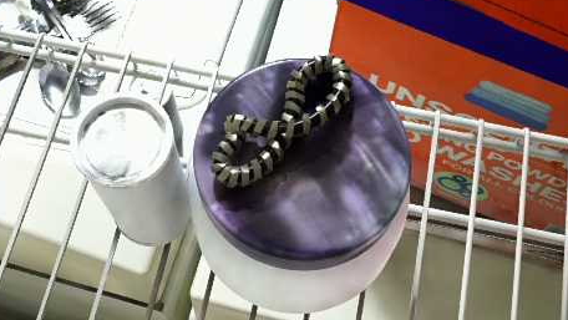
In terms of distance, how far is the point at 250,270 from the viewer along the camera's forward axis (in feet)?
1.030

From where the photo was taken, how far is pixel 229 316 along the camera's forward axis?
624mm

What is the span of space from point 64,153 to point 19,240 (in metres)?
0.076

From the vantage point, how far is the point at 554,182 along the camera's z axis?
1.961ft

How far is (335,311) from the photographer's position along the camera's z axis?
605 mm

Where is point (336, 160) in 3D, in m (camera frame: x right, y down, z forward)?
(0.022, 0.000, 0.303)

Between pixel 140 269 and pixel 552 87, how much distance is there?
34.4cm

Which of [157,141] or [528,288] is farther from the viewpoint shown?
[528,288]

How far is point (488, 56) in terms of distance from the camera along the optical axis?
1.625ft

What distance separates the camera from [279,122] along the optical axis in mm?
298

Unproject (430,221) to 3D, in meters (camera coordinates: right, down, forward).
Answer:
(0.141, 0.059, 0.713)

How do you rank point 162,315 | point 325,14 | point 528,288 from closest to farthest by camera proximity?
point 528,288 < point 162,315 < point 325,14

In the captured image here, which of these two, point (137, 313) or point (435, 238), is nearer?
point (435, 238)

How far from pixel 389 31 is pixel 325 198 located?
253mm

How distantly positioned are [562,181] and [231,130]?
1.259ft

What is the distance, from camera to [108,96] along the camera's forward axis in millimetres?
306

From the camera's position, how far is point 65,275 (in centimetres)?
66.8

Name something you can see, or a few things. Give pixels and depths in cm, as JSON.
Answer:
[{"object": "white cylindrical container", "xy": [150, 201], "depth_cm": 31.8}, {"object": "striped hair tie", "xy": [299, 126], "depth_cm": 29.7}]
